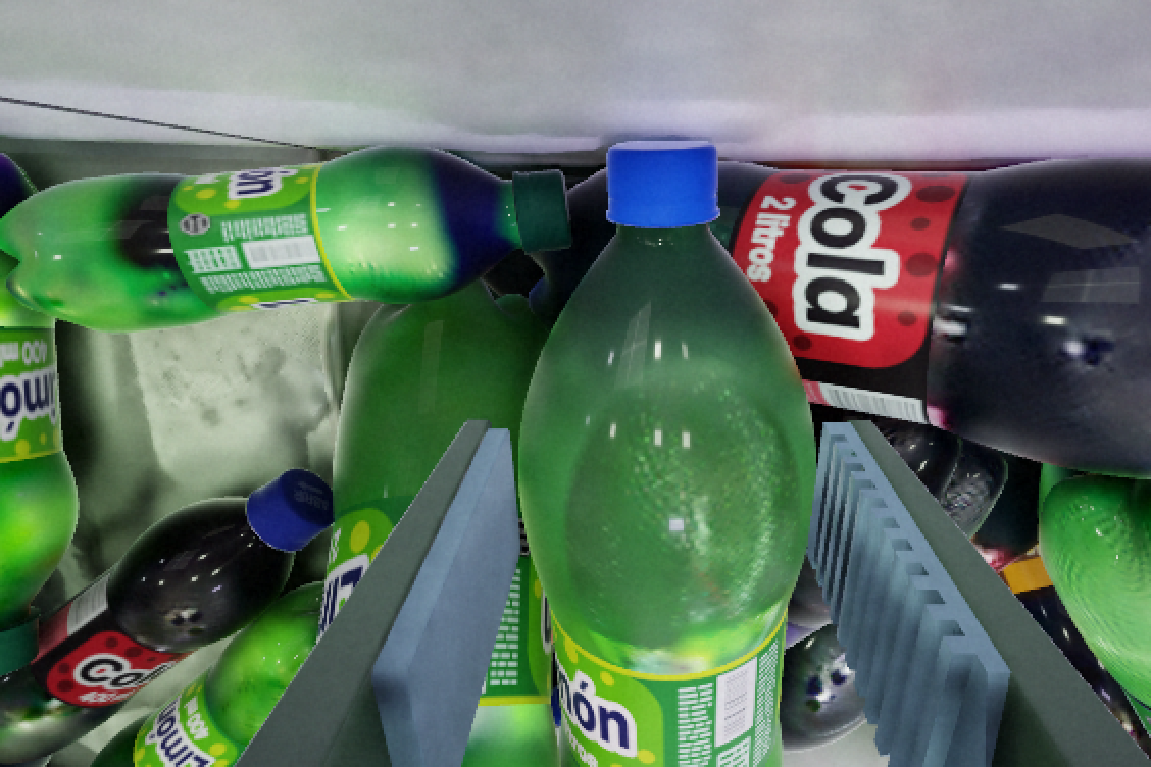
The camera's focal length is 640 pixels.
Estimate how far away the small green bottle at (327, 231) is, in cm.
21.2
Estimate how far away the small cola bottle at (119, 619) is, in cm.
27.8
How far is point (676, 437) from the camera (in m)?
0.16
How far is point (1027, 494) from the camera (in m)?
0.31
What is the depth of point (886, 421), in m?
0.26
